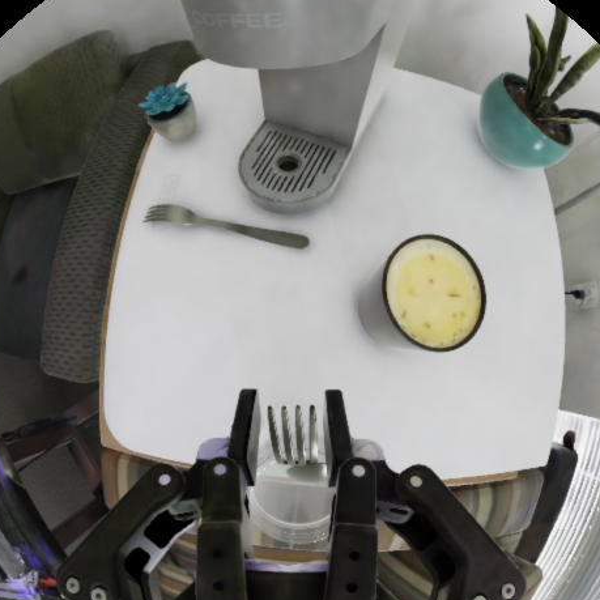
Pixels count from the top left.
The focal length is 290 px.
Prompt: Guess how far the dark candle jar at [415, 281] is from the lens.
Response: 20.6 cm

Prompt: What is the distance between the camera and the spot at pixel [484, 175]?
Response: 33.2 cm

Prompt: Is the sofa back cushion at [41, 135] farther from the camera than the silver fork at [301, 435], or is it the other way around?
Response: the sofa back cushion

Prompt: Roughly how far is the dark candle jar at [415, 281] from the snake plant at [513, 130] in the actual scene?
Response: 27.5 cm

